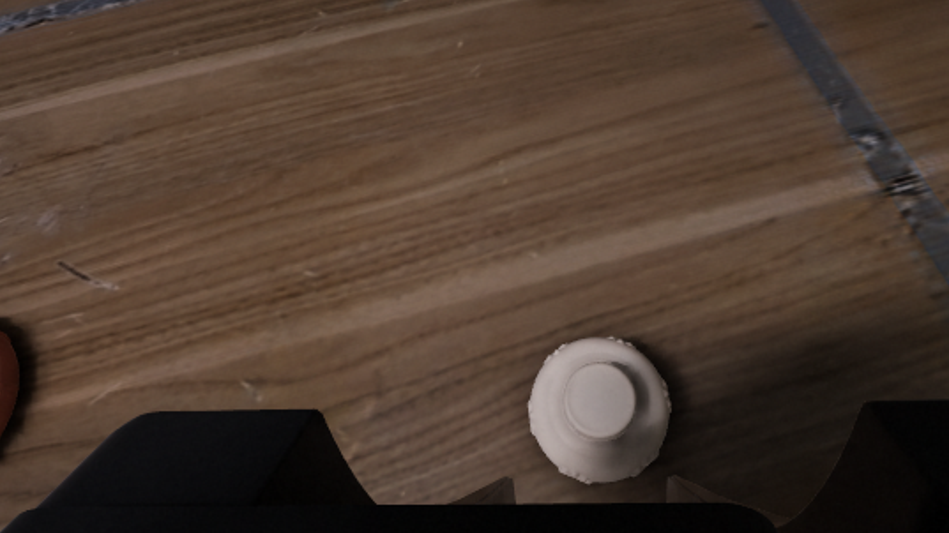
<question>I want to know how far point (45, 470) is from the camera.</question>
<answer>~21.6 centimeters.</answer>
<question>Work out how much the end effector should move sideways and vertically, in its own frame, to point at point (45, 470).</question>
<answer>Left: 21.3 centimeters and down: 4.9 centimeters.</answer>
